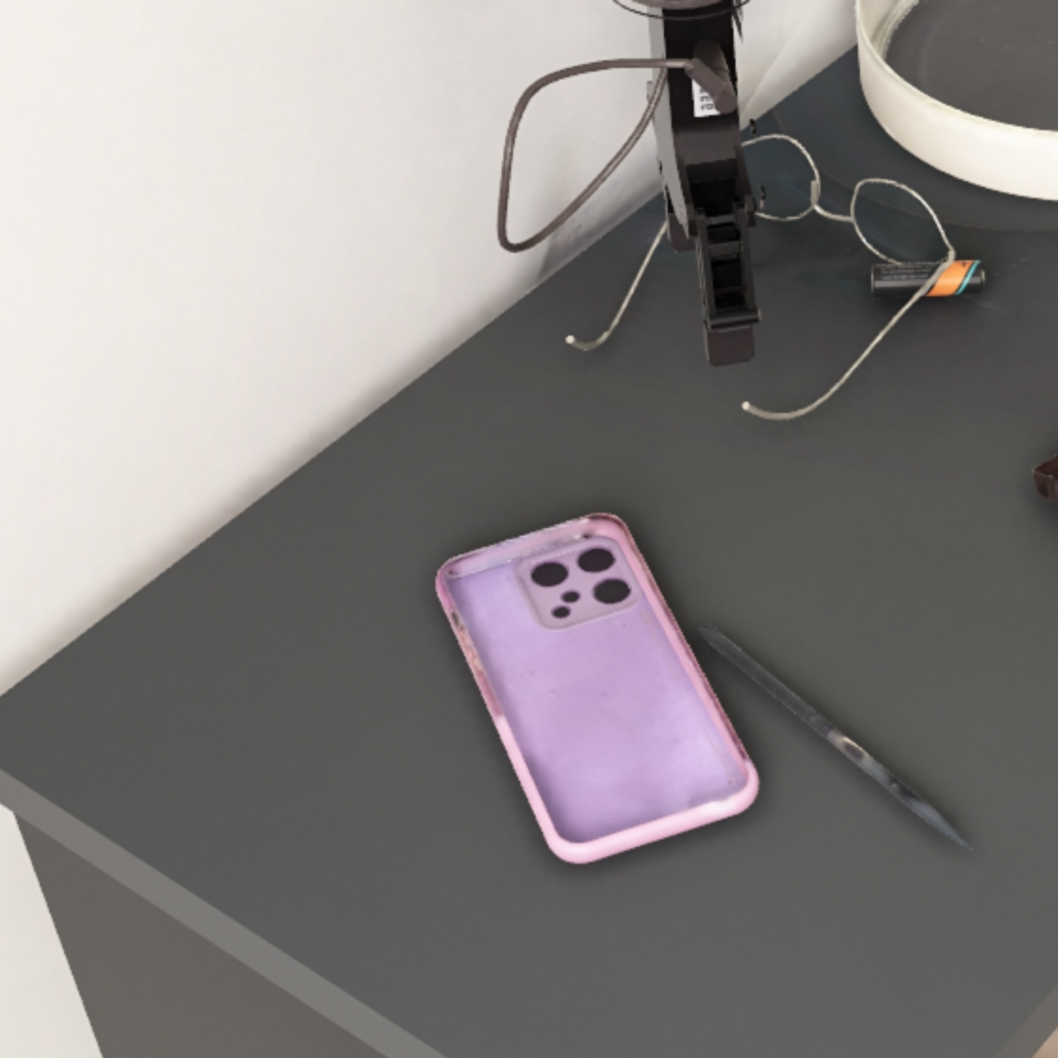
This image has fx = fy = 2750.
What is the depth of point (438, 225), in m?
1.16
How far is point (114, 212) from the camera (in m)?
1.00
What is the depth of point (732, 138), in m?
1.01
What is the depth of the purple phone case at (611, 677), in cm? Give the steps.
Physical size ≈ 8.0 cm
Edge pixels: (497, 728), (687, 644)
Size in pixels = sqrt((687 - 497)^2 + (728 - 644)^2) = 208 px
Distance from the camera = focal length * physical size / size in pixels = 2750 * 8.0 / 208 = 105.8 cm
